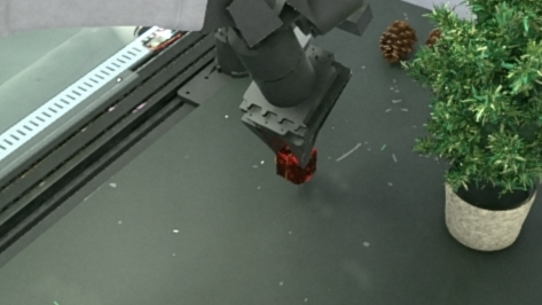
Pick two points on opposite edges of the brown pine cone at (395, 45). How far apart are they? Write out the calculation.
Physical size ≈ 5.5 cm
Opposite edges: (386, 59), (410, 25)
Size in the image = √((410 - 386)² + (59 - 25)²) = 42 px
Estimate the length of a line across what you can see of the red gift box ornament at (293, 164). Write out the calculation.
Physical size ≈ 4.7 cm
Opposite edges: (275, 162), (316, 167)
Size in the image = √((316 - 275)² + (167 - 162)²) = 41 px
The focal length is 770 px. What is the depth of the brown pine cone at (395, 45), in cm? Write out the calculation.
Distance from the camera = focal length × physical size / size in the image = 770 × 5.5 / 42 = 100.8 cm
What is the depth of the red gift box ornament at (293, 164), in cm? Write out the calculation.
Distance from the camera = focal length × physical size / size in the image = 770 × 4.7 / 41 = 88.3 cm
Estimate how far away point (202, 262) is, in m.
0.832
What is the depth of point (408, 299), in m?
0.778
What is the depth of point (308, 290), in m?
0.795
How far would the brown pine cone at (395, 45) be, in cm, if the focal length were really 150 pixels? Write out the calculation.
Distance from the camera = focal length × physical size / size in the image = 150 × 5.5 / 42 = 19.6 cm
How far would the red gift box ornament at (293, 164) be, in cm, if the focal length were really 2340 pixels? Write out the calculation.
Distance from the camera = focal length × physical size / size in the image = 2340 × 4.7 / 41 = 268.2 cm
